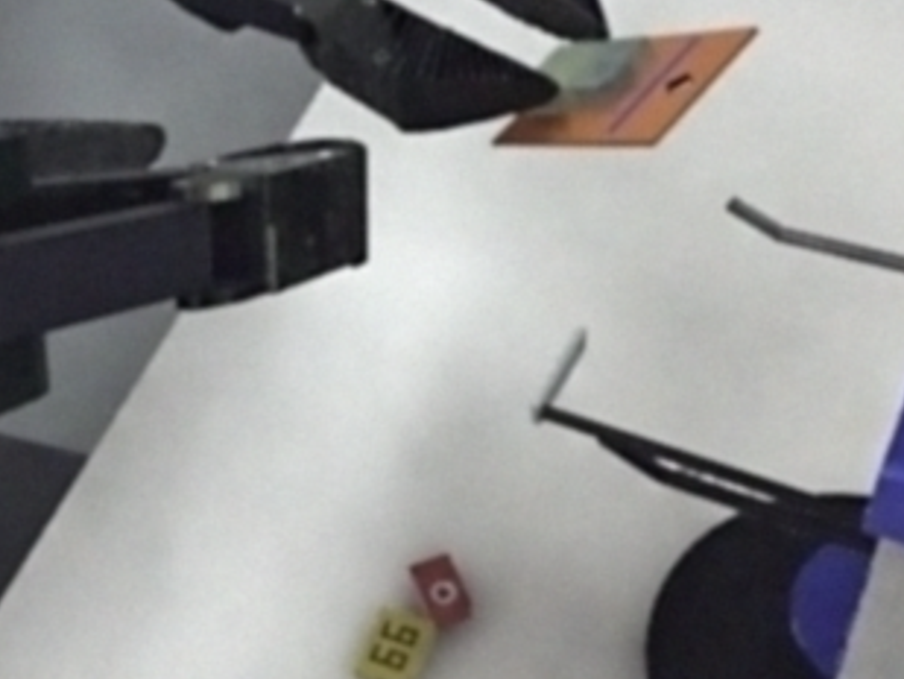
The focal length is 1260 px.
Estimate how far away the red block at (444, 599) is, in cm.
44.4
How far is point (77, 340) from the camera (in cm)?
173.3
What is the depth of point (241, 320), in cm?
58.9
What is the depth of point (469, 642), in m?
0.453
